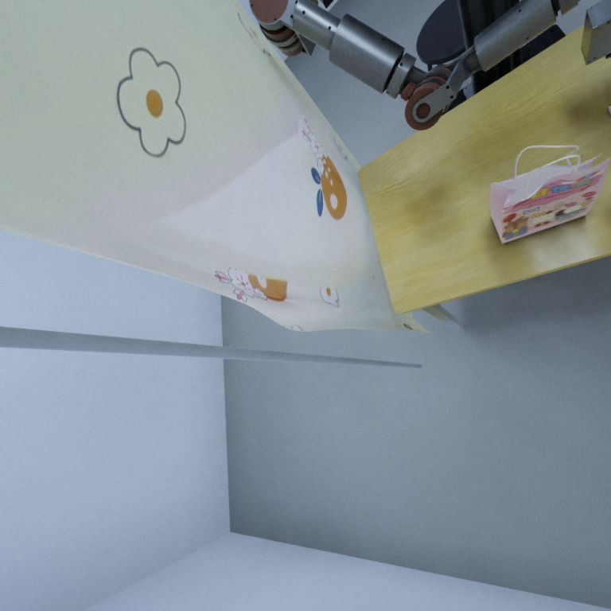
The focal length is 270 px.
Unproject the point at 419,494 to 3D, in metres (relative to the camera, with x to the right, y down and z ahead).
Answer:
(0.549, 0.908, 1.299)

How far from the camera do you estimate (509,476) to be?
3.654 feet

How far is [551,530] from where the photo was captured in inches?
39.89

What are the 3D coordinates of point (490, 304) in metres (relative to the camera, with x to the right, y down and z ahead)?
(0.869, -0.006, 1.270)

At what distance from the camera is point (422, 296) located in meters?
0.747

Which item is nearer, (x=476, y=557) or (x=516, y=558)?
(x=516, y=558)

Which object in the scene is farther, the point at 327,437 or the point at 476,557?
the point at 327,437

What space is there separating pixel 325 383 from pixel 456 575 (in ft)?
3.341

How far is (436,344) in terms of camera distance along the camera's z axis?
1.381 m

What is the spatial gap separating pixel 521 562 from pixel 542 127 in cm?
149.8

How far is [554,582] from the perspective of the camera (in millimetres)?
985

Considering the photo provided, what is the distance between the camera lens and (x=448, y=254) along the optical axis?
2.381 feet

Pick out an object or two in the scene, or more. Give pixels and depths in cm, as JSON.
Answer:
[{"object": "pink paper bag", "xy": [518, 196], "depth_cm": 60.5}]

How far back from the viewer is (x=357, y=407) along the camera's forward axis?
1576 mm

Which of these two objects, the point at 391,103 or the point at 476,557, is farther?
the point at 391,103

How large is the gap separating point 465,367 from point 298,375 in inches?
40.30

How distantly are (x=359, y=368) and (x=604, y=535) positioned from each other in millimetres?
1070

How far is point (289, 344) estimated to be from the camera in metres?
1.993
